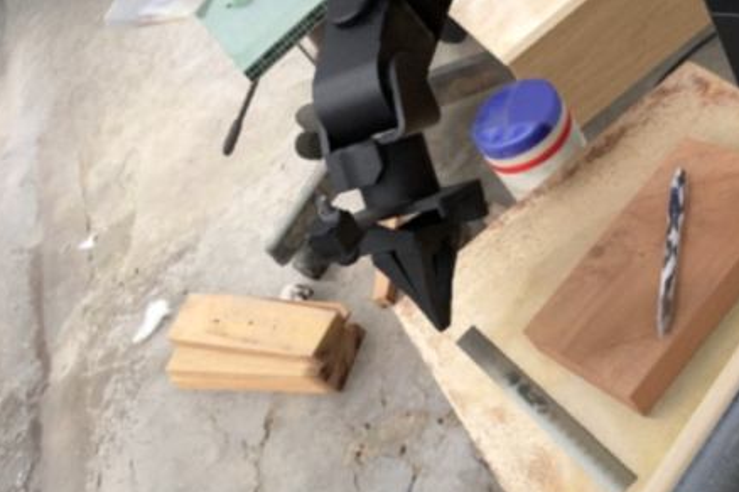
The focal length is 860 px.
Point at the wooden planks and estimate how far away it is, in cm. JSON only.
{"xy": [316, 331], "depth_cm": 123.5}
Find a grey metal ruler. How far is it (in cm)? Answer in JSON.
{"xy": [480, 344], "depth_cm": 67.7}
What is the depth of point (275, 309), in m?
1.315
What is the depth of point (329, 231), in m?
0.543
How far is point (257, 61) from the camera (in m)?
1.062
